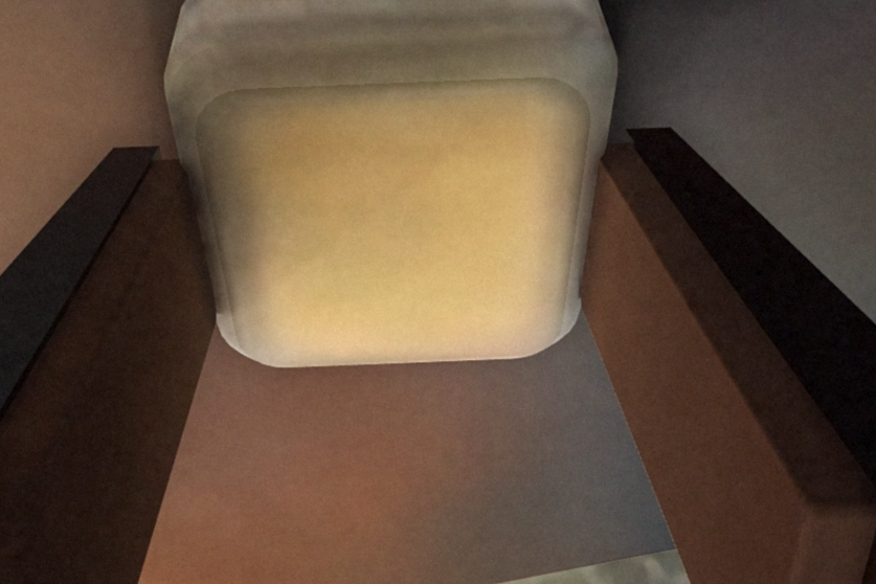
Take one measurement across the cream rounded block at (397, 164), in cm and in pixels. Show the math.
Real span ≈ 3.1 cm
Edge pixels: (187, 173), (600, 157)
Span in pixels = √((600 − 187)² + (173 − 157)²) = 413 px
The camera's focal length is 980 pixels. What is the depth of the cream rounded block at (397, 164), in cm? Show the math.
Depth = focal length × real span ÷ span in pixels = 980 × 3.1 ÷ 413 = 7.4 cm
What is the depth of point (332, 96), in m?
0.069
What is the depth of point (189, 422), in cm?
12.7
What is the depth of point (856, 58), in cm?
9.2
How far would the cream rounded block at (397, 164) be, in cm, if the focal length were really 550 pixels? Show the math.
Depth = focal length × real span ÷ span in pixels = 550 × 3.1 ÷ 413 = 4.1 cm
